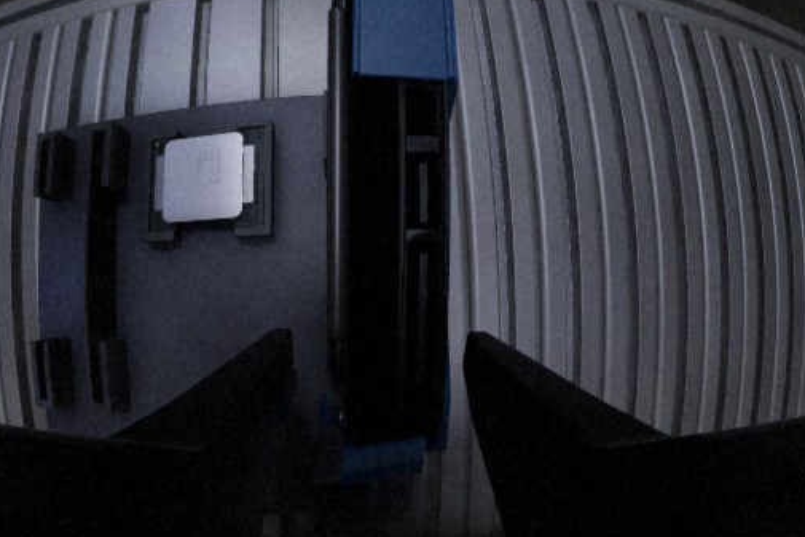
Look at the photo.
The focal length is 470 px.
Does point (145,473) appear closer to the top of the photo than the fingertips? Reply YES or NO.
NO.
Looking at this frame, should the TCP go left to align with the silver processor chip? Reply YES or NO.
YES
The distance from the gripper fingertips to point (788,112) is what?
About 0.391 metres straight-line.
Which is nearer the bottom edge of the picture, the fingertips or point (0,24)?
The fingertips are nearer the bottom of the picture than point (0,24).
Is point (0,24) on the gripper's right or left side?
Left!
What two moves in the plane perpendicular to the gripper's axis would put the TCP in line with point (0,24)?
It's 0.256 metres to the left and 0.139 metres up in the gripper's frame.
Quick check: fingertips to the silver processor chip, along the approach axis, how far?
It's 0.121 metres.
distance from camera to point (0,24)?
It's roughly 0.234 metres from the lens.
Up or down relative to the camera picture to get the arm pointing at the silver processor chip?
Move up in the image.
